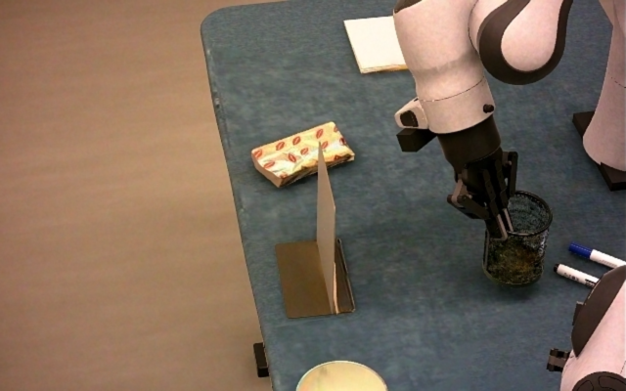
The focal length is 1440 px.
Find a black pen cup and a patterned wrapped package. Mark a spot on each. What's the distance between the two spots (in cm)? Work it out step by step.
Black pen cup: pixel (504, 256), depth ≈ 189.4 cm
Patterned wrapped package: pixel (274, 159), depth ≈ 212.3 cm
Offset in the image plane ≈ 33.7 cm
Depth offset = 212.3 - 189.4 = 22.9 cm
Distance = √(offset in the image plane² + depth offset²) = √(33.7² + 22.9²) = 40.7 cm
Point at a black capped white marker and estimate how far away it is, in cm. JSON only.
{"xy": [582, 276], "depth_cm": 197.0}
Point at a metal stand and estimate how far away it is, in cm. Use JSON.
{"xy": [309, 294], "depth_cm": 195.3}
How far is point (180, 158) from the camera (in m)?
3.333
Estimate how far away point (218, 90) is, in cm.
230.2
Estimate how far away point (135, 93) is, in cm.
352.0
